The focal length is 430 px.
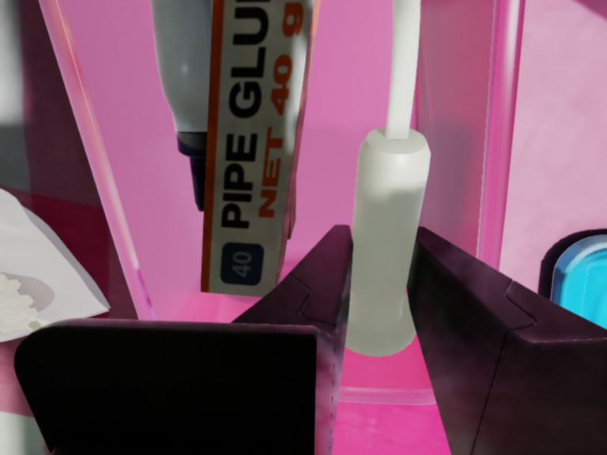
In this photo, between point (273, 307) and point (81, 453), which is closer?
point (81, 453)

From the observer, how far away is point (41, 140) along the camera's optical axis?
189mm

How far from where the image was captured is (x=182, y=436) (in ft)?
0.14

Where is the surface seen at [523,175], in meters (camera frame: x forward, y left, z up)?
(0.184, -0.095, 0.022)

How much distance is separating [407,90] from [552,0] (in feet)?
0.41

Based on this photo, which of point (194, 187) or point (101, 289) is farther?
point (101, 289)

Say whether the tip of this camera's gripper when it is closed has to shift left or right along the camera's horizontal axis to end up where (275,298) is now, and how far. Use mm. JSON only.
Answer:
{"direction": "left", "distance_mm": 22}

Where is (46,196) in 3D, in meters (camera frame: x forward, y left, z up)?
(0.200, 0.121, 0.015)

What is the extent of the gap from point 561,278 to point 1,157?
25.8 cm

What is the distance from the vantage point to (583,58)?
164mm

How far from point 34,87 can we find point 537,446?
20.9 cm

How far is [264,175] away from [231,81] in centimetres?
3.0

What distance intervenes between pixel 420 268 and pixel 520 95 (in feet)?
0.38

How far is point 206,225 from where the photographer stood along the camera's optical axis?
146 mm

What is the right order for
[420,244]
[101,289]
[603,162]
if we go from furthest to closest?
[101,289] → [603,162] → [420,244]

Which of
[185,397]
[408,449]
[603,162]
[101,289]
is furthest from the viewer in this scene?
[408,449]

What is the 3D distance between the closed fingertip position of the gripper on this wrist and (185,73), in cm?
7.8

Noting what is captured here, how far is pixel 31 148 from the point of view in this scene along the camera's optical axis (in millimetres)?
191

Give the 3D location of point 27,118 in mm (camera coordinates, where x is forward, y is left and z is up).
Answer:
(185, 120, 47)

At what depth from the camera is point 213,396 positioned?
41mm

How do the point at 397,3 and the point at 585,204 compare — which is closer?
the point at 397,3

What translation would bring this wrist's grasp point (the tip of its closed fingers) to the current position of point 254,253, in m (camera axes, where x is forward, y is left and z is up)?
(0.037, 0.035, -0.005)

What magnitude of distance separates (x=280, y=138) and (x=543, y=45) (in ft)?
0.37

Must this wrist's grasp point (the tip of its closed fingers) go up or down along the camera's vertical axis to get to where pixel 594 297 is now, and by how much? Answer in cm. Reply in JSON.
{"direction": "down", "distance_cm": 2.9}

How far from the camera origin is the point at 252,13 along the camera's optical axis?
11.7 centimetres

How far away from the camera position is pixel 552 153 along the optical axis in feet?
0.59

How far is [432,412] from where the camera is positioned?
0.801 ft
